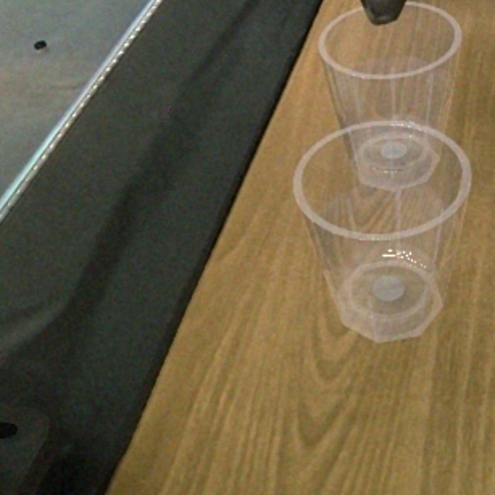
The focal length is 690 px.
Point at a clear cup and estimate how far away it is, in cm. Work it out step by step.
Location: (411, 210)
Opposite edges: (362, 122), (431, 322)
Size in pixels = sqrt((431 - 362)**2 + (322 - 122)**2) = 212 px
Real size ~ 8.6 cm
Distance from the camera = focal length * real size / size in pixels = 690 * 8.6 / 212 = 28.0 cm
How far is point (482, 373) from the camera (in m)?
0.27
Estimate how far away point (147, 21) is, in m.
0.49
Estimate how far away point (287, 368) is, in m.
0.28
